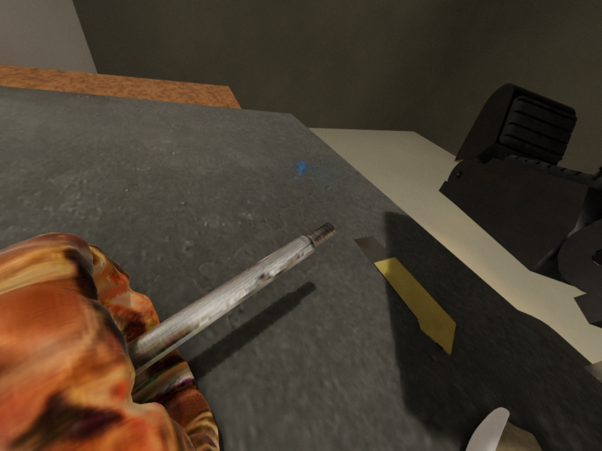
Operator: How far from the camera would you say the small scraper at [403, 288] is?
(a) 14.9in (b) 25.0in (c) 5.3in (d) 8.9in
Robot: c
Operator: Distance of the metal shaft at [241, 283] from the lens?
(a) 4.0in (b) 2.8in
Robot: b
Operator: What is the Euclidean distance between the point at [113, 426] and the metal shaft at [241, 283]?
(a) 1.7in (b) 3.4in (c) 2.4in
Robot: a
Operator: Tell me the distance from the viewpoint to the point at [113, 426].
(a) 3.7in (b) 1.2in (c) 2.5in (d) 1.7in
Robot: b
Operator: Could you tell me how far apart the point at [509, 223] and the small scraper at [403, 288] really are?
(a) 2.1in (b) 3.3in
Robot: b
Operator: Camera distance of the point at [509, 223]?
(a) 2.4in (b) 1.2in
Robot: a
